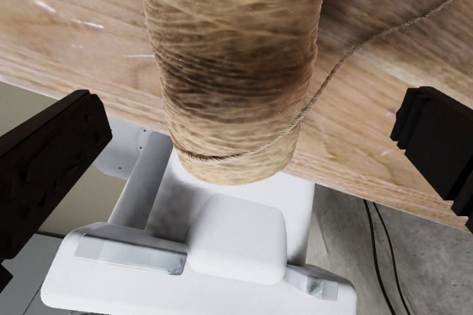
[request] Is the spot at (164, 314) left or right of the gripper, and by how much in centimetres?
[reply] Should be 12.7 cm to the left.
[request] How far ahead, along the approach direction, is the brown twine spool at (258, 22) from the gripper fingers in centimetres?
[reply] Looks like 1.8 cm.
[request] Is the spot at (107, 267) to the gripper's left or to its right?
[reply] That's left.
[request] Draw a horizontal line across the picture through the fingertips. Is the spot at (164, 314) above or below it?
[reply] In the picture, the spot at (164, 314) is below the fingertips.
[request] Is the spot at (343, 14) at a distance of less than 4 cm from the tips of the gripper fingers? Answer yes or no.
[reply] no
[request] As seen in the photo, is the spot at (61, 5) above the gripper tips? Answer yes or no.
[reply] Yes.
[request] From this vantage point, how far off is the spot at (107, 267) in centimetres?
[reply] Somewhere near 35.2 cm.
